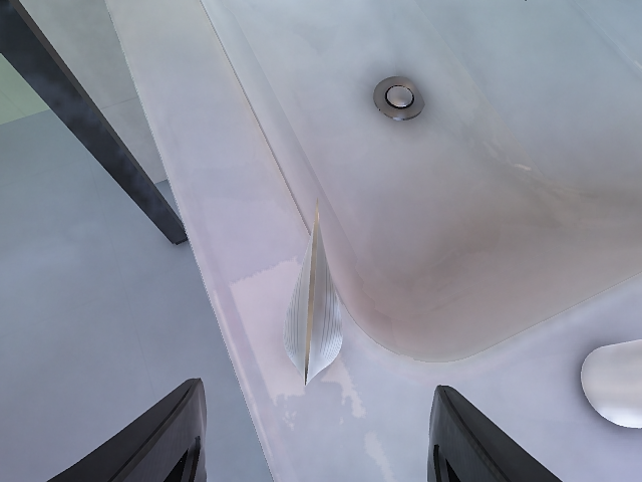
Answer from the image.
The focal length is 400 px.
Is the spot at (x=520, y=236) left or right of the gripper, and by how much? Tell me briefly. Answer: Maybe 18.5 cm right.
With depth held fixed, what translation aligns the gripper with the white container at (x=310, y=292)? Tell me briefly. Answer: About 0.2 cm left and 1.6 cm up.
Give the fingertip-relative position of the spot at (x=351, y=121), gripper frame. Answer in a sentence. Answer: I'd say 3.1 cm right, 1.6 cm up and 38.7 cm forward.
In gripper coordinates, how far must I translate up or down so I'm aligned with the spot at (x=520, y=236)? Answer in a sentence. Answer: The gripper's vertical error to the spot at (x=520, y=236), expressed in its own frame, is 7.5 cm down.
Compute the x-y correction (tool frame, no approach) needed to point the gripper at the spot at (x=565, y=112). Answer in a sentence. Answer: Go 22.4 cm right and 3.1 cm up.
